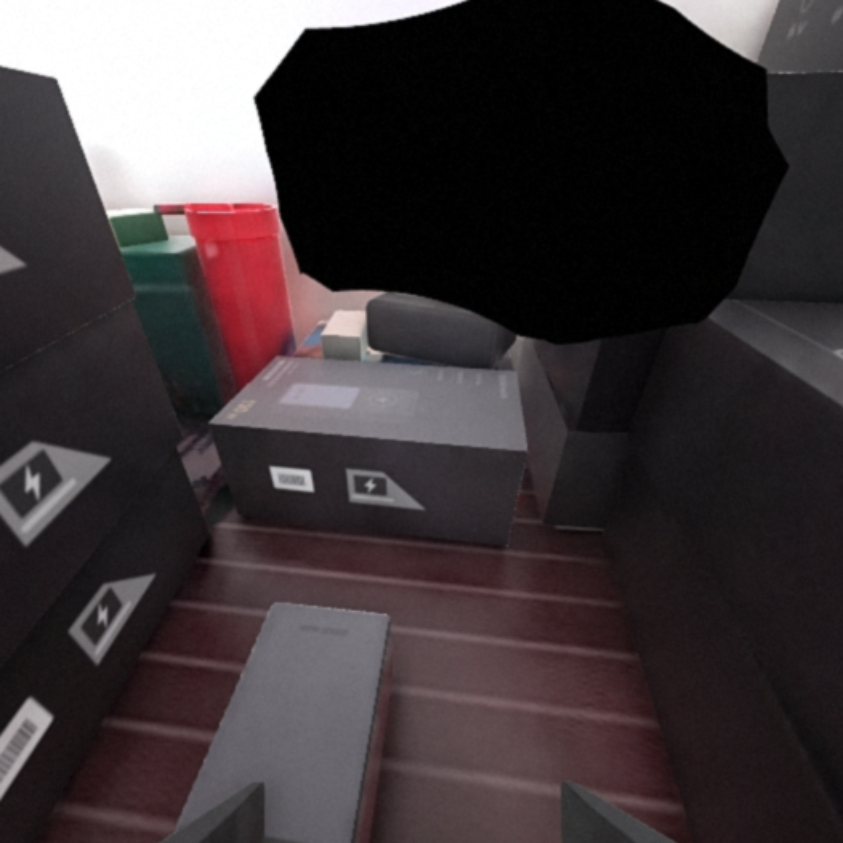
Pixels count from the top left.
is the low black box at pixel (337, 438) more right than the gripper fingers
No.
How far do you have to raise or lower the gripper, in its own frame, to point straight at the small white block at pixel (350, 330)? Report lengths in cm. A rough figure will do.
For the arm to point straight at the small white block at pixel (350, 330), its up/down shift in the gripper's frame is 19 cm up.
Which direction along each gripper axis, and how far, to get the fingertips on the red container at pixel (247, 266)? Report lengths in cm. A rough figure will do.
The fingertips will meet the red container at pixel (247, 266) after a gripper-frame move of 12 cm left, 23 cm up and 21 cm forward.
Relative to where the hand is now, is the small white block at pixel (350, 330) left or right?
The side of the gripper that the small white block at pixel (350, 330) is on is the left.
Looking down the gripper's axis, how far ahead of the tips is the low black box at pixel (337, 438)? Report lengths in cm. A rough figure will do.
Counting only the direction the gripper points, the low black box at pixel (337, 438) is ahead of the jaw tips by 14 cm.
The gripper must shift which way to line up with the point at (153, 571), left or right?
The point at (153, 571) is positioned to the gripper's left.
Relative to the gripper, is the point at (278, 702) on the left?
Yes.
